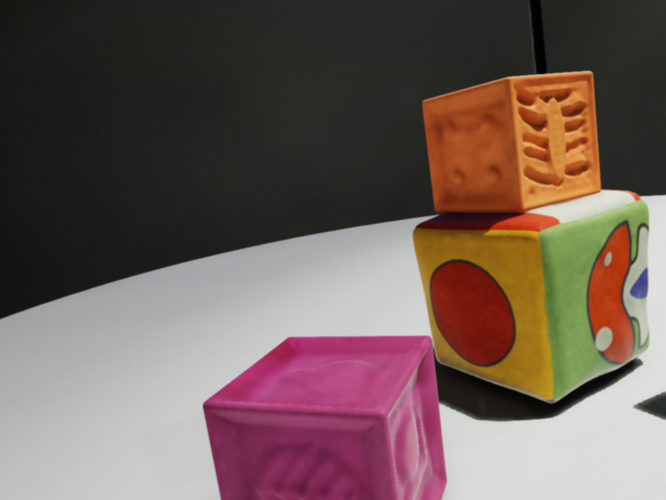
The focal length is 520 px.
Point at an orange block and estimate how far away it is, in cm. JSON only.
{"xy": [498, 120], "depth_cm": 21.7}
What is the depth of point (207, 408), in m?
0.144
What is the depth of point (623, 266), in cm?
22.0
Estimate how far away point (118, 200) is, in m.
0.890
